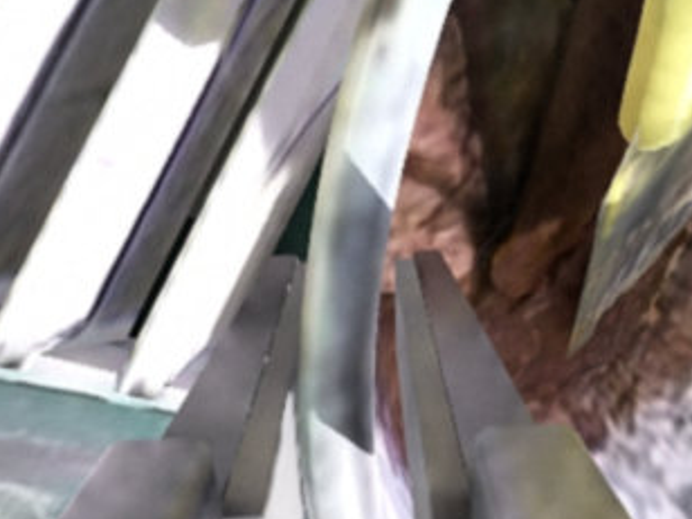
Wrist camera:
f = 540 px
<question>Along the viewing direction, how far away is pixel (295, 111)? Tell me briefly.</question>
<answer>Pixel (295, 111) appears at a camera distance of 179 mm.</answer>
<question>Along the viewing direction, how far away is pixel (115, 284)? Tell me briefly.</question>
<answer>Pixel (115, 284) appears at a camera distance of 181 mm.</answer>
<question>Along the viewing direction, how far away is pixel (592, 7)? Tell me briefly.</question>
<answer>Pixel (592, 7) appears at a camera distance of 131 mm.</answer>
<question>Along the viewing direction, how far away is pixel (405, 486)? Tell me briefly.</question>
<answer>Pixel (405, 486) appears at a camera distance of 108 mm.</answer>
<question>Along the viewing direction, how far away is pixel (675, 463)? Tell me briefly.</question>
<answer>Pixel (675, 463) appears at a camera distance of 168 mm.</answer>
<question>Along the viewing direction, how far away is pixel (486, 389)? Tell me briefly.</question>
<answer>Pixel (486, 389) appears at a camera distance of 50 mm.</answer>
